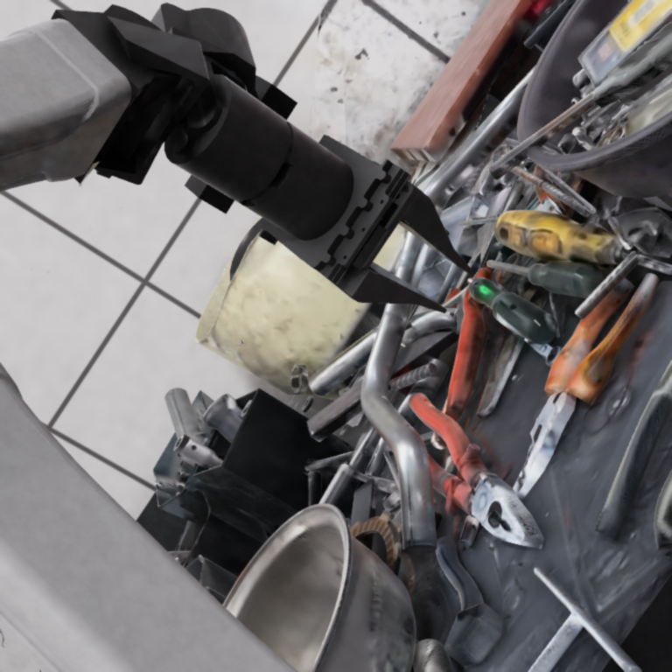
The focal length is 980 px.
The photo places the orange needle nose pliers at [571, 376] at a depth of 60.8 centimeters.
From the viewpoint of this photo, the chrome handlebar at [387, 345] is 80.5 centimeters away.
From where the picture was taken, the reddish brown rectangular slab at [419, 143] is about 99.8 centimeters away.
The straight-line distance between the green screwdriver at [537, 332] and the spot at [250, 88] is 25.2 centimeters.
